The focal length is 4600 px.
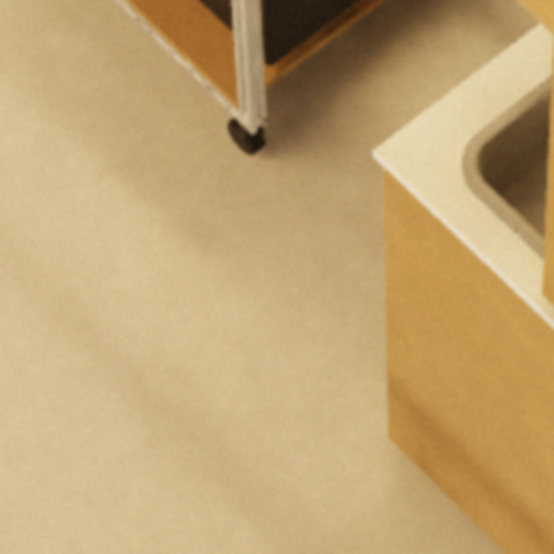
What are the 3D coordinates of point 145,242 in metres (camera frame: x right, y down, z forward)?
(-0.129, -0.034, 4.535)

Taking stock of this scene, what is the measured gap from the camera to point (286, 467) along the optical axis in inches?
173.38

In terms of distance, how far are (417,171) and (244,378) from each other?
0.563 m

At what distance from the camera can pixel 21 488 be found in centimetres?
440.1

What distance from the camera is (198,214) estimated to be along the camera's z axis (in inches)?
179.11

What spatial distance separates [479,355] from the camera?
13.400ft

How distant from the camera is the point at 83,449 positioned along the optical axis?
4.420m

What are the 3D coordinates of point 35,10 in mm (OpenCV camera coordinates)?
(-246, -272, 4677)

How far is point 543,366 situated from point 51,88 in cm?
84.1

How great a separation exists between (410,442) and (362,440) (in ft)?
0.202

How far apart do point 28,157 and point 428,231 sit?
70.7 centimetres

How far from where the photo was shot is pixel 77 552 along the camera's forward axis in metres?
4.364

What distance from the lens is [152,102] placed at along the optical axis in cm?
461.8

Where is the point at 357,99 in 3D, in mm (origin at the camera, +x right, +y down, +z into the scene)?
(81, -178, 4612)

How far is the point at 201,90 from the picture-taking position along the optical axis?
4623mm

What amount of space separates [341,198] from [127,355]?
0.272 m

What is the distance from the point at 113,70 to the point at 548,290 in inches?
35.26

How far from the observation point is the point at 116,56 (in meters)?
4.647
